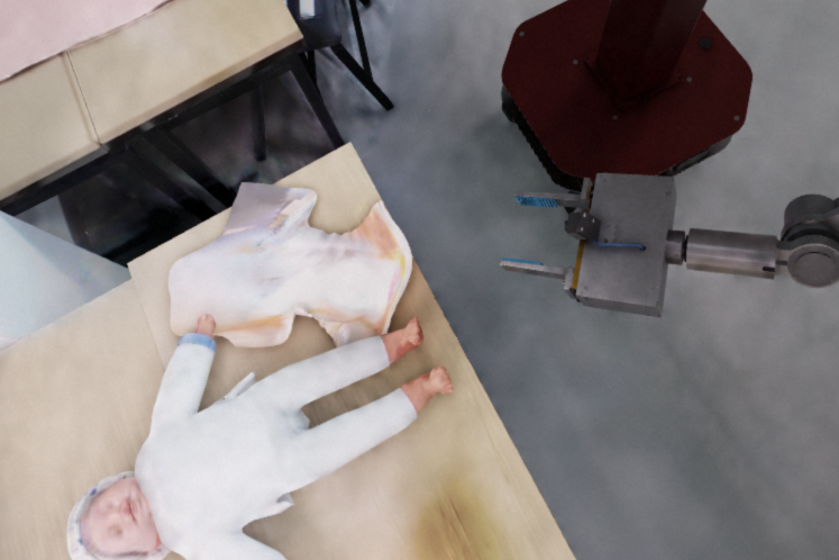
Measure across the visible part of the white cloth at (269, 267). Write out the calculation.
Physical size ≈ 35.1 cm
Endpoints: (183, 257), (406, 283)
Apparent size = √((406 - 183)² + (283 - 257)²) = 225 px
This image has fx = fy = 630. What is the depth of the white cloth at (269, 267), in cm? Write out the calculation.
Distance = focal length · physical size / apparent size = 630 · 35.1 / 225 = 98.3 cm
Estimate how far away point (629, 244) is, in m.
0.654
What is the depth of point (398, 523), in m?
0.836
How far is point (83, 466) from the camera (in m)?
0.896
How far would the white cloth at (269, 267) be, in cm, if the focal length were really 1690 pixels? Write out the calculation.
Distance = focal length · physical size / apparent size = 1690 · 35.1 / 225 = 263.6 cm
